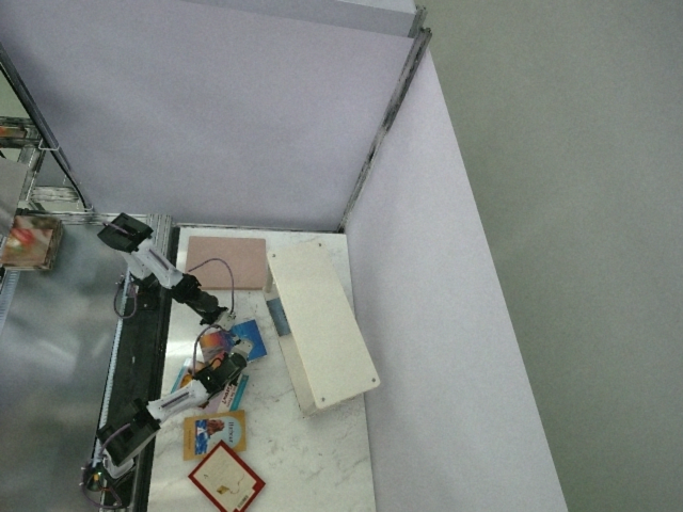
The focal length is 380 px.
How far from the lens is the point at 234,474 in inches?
47.76

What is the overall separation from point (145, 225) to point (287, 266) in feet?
1.39

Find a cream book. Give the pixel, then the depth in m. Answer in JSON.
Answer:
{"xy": [224, 486], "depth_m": 1.190}

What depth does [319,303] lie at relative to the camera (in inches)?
46.64

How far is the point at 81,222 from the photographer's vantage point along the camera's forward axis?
4.943 feet

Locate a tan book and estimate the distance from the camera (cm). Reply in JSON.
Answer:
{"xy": [227, 426], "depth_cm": 127.9}

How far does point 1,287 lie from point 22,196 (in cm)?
38.6

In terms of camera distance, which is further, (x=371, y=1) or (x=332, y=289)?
(x=371, y=1)

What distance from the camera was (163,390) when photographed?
1.29 meters

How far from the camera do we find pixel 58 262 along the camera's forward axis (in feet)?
4.61

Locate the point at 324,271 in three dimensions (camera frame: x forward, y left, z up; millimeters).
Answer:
(1240, 53, -50)

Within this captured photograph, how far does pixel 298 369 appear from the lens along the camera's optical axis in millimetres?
1356

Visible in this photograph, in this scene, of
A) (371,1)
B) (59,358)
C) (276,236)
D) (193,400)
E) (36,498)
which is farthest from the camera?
(276,236)

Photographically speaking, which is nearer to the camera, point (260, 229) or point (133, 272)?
point (133, 272)

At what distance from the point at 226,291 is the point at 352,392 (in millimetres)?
681

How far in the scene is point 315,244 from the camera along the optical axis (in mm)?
1278

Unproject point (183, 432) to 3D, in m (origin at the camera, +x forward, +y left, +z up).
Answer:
(1.249, 0.515, -0.574)

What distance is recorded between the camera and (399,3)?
111.9cm

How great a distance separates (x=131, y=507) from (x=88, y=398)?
358 millimetres
